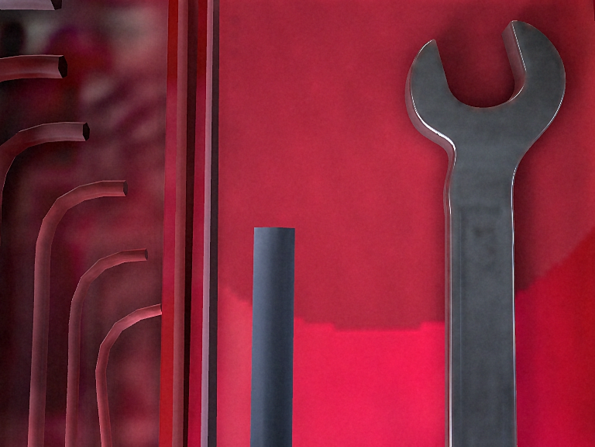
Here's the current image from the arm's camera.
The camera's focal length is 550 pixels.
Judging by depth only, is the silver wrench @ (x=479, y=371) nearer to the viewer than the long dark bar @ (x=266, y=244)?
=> No.
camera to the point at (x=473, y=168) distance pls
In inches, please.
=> 5.3 inches.
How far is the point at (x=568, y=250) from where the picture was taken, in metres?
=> 0.137 metres.
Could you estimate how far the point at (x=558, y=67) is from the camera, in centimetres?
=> 13.5 centimetres.
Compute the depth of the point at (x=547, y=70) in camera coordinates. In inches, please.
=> 5.3 inches.
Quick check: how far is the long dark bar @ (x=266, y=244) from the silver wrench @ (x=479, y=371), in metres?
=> 0.081 metres.
